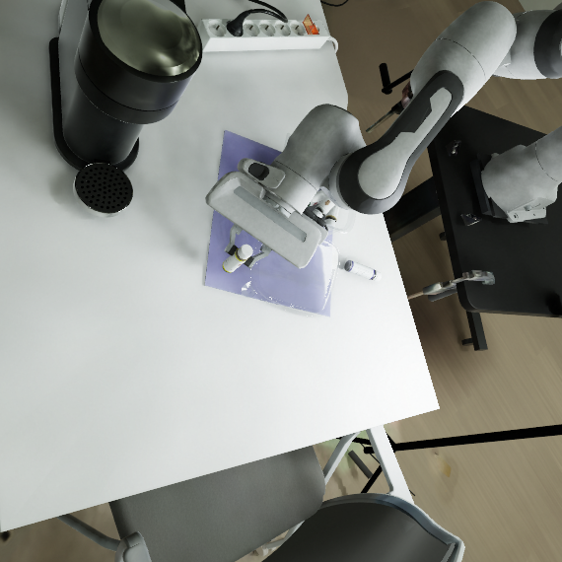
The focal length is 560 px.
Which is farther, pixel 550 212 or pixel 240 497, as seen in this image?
pixel 550 212

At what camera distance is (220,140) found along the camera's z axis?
106.6 cm

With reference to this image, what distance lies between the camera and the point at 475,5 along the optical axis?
901mm

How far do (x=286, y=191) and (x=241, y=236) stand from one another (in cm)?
17.4

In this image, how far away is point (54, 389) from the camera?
78.1cm

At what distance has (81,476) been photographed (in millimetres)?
763

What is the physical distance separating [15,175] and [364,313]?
0.667 metres

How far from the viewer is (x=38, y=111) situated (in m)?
0.900

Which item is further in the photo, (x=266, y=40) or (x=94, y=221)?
(x=266, y=40)

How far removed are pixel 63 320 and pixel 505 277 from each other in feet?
3.300

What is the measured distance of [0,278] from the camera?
791mm

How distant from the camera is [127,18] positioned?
66.0 cm

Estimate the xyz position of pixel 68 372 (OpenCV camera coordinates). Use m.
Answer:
(-0.305, 0.131, 0.797)

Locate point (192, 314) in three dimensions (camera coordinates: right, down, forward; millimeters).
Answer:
(-146, 55, 922)

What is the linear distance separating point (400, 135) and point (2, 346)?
64.0 centimetres

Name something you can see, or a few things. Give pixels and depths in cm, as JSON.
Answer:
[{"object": "black coffee machine", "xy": [109, 55], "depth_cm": 64.8}, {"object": "white power strip", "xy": [210, 33], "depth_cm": 108.5}, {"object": "black power cable", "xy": [284, 17], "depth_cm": 116.8}]

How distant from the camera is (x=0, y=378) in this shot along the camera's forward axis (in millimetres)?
752

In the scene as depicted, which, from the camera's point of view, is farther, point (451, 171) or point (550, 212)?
point (550, 212)
